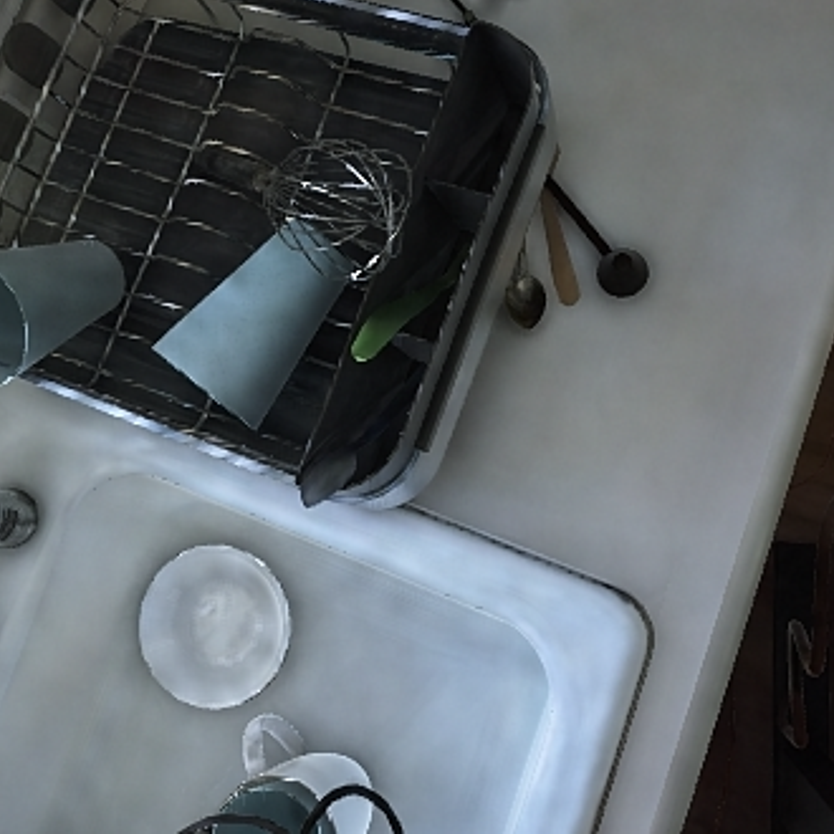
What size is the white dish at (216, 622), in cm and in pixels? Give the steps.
Physical span ≈ 13.6 cm
Edges: (214, 545), (214, 707)
Apparent span = 707 − 545 = 162 px
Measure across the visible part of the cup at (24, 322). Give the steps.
Physical span ≈ 8.0 cm
Edges: (16, 247), (29, 365)
Apparent span = √((29 − 16)² + (365 − 247)²) = 119 px
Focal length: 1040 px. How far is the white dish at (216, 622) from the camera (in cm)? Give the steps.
Distance = focal length × physical span ÷ apparent span = 1040 × 13.6 ÷ 162 = 87.3 cm
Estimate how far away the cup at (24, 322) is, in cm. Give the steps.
Distance = focal length × physical span ÷ apparent span = 1040 × 8.0 ÷ 119 = 69.9 cm
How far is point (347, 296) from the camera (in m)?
0.760
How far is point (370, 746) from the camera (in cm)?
89.6
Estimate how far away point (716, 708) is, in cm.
68.0
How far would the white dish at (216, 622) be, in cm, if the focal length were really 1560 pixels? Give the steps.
Distance = focal length × physical span ÷ apparent span = 1560 × 13.6 ÷ 162 = 131.0 cm
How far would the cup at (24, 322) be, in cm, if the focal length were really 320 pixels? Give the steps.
Distance = focal length × physical span ÷ apparent span = 320 × 8.0 ÷ 119 = 21.5 cm
